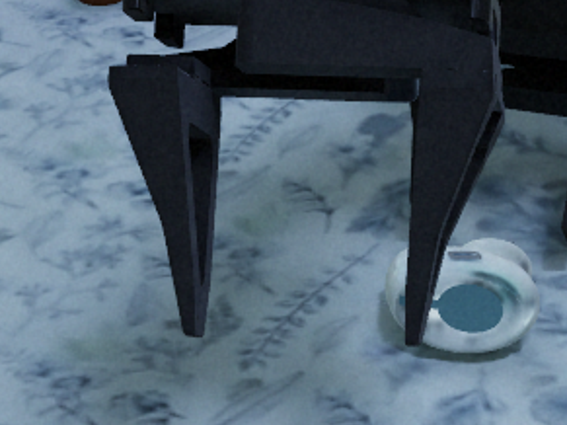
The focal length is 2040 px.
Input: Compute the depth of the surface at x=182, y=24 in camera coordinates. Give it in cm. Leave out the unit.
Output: 62.2
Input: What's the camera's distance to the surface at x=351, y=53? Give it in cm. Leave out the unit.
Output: 55.3
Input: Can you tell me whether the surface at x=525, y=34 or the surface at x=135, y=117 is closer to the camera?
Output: surface at x=135, y=117
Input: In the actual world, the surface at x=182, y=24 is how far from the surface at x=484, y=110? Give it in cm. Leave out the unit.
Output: 11.7
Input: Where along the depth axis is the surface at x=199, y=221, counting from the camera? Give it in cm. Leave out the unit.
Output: 59.8
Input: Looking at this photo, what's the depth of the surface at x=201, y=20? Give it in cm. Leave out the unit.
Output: 61.8
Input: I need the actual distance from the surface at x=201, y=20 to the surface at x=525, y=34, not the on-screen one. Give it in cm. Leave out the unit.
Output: 26.0
